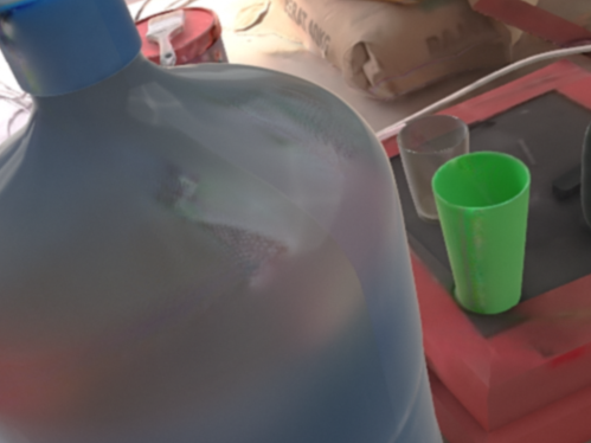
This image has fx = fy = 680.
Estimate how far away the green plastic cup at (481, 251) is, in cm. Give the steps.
Real size ≈ 13.9 cm
Opposite edges: (481, 151), (481, 313)
Apparent size = 313 - 151 = 162 px
Distance from the camera = focal length * real size / apparent size = 680 * 13.9 / 162 = 58.3 cm
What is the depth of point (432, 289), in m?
0.624
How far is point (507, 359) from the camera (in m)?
0.547
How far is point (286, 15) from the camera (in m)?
1.373
